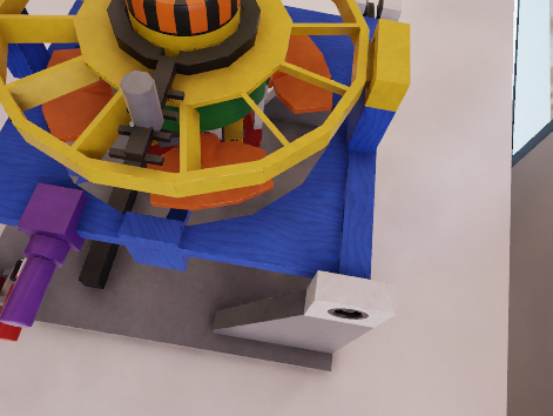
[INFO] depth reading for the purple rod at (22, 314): 8.9 inches
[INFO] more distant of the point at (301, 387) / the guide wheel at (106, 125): the point at (301, 387)
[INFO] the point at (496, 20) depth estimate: 25.3 inches
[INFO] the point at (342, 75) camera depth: 13.1 inches
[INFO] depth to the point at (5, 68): 9.3 inches
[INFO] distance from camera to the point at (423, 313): 16.5 inches
